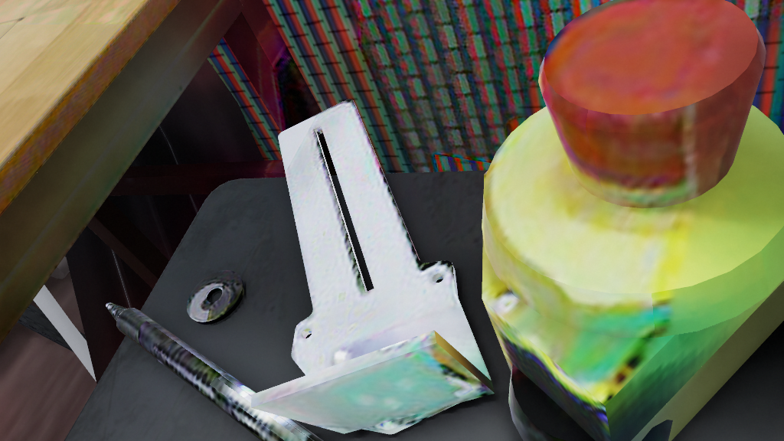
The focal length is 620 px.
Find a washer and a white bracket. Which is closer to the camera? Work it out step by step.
Washer: at (213, 309), depth ≈ 24.4 cm
White bracket: at (409, 346), depth ≈ 16.2 cm
Comparison: 16.2 < 24.4
Closer: white bracket
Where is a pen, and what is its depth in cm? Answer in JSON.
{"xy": [215, 378], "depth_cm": 20.9}
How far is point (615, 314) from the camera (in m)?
0.126
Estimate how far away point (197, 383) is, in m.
0.214
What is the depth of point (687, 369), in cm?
14.1
